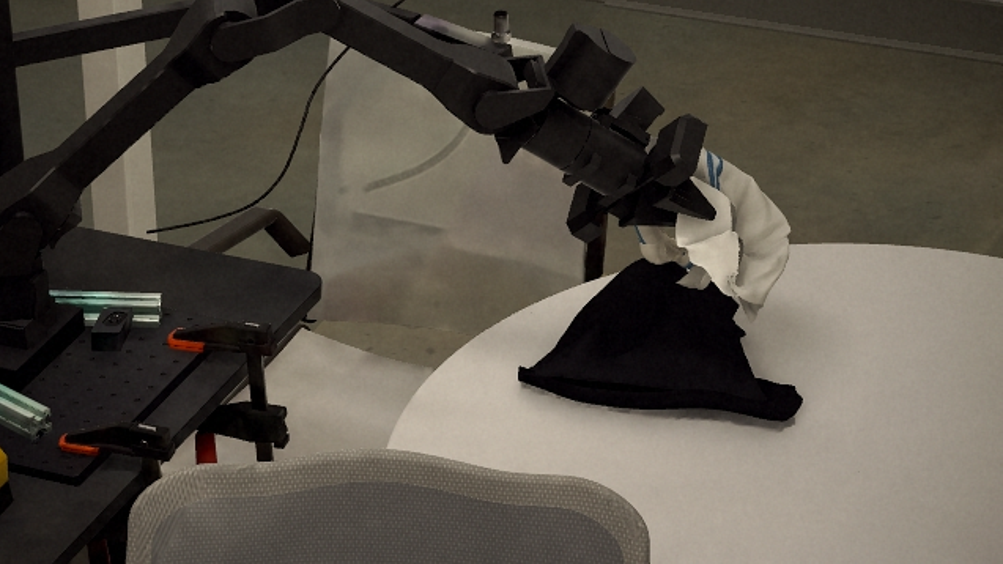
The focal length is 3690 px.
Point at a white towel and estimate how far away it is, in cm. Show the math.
Location: (739, 230)
Edge pixels: (686, 286), (754, 180)
Size in pixels = √((754 - 686)² + (286 - 180)²) = 126 px
True size ≈ 12.3 cm
Distance from the camera = focal length · true size / size in pixels = 3690 · 12.3 / 126 = 360.2 cm
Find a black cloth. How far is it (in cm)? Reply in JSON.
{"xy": [638, 325], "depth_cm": 363.9}
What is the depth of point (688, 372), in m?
3.564
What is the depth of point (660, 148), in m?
3.391
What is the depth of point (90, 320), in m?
3.511
